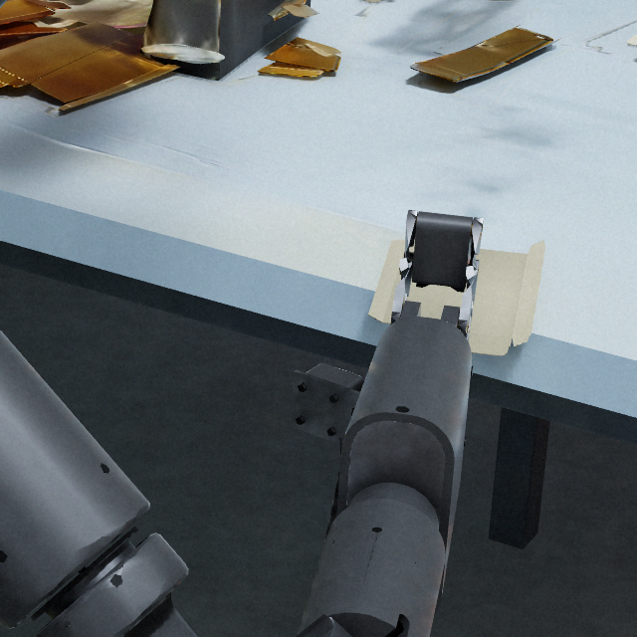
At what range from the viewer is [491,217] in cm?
126.1

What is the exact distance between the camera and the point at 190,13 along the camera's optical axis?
1424 mm

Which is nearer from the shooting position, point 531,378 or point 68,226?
point 531,378

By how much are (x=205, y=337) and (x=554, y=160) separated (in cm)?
147.1

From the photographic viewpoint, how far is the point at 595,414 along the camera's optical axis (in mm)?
1185

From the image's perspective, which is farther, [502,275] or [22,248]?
[22,248]

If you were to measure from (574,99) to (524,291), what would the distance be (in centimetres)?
30.0

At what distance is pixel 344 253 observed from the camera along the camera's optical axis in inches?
47.54

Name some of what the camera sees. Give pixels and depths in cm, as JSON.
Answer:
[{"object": "bent orange-brown carton", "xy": [305, 54], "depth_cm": 146.1}, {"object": "flattened golden-brown carton", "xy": [462, 69], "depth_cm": 144.9}]

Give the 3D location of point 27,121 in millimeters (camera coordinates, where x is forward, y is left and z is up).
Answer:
(1353, 170, 115)

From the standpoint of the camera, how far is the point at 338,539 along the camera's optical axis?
0.86 metres

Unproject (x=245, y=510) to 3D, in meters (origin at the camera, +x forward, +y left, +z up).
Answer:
(2.422, 0.076, -0.200)

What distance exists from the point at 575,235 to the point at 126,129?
0.914 ft

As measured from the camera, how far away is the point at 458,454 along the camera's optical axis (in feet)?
3.06

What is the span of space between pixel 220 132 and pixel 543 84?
230 millimetres

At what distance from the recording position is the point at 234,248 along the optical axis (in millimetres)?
1205

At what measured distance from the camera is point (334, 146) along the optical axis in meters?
1.34

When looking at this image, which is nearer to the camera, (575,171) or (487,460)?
(575,171)
